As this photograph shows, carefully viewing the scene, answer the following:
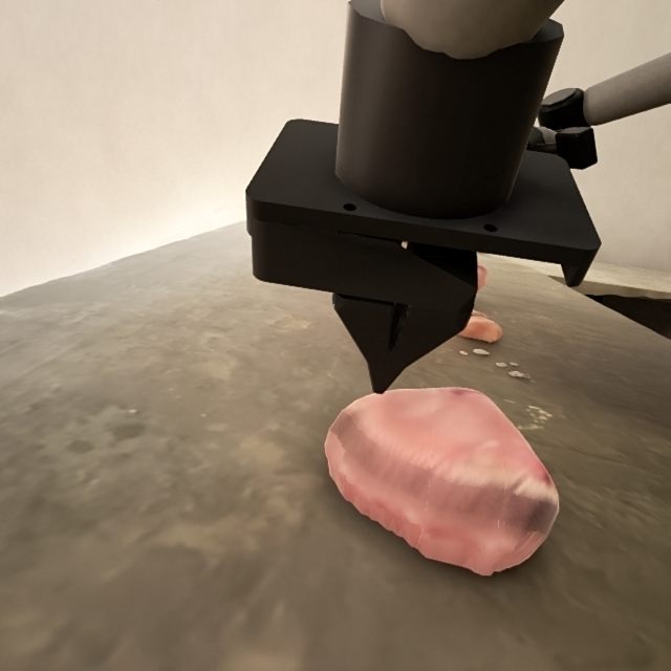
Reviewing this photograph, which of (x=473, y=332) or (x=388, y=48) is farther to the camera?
(x=473, y=332)

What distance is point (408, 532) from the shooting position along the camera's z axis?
20.5cm

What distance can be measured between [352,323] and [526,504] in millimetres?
92

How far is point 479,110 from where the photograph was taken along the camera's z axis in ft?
0.414

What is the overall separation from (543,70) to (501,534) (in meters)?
0.150

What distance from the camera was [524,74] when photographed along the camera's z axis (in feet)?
0.407

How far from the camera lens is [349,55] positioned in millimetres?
137

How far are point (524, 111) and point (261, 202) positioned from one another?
0.241ft

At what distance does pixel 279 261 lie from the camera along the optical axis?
15.7cm

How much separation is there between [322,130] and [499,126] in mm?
75

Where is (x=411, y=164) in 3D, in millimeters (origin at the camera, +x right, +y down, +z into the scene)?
(20, -45, 137)

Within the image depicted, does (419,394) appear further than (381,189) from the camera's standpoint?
Yes

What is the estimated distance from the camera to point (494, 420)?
0.216 m

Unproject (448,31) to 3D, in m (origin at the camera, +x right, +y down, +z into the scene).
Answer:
(0.025, -0.067, 0.113)

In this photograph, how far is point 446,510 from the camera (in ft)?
0.633

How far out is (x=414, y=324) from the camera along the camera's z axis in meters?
0.167

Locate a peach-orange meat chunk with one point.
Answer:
(483, 331)

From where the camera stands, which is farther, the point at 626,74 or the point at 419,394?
the point at 626,74
